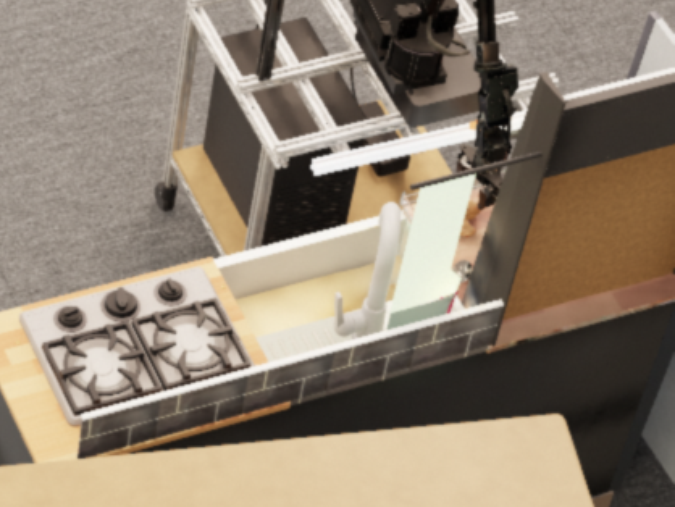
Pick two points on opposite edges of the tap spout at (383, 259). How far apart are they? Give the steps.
True span: about 16.7 cm
Edges: (376, 311), (392, 201)
Apparent span = sqrt((392 - 376)^2 + (311 - 201)^2) = 111 px
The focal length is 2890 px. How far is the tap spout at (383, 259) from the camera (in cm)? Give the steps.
Distance = focal length * true span / apparent span = 2890 * 16.7 / 111 = 434.8 cm
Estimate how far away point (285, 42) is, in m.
4.61
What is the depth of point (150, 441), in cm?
407.9
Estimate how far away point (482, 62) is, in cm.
418.0
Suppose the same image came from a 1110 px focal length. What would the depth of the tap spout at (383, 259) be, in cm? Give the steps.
Distance = focal length * true span / apparent span = 1110 * 16.7 / 111 = 167.0 cm
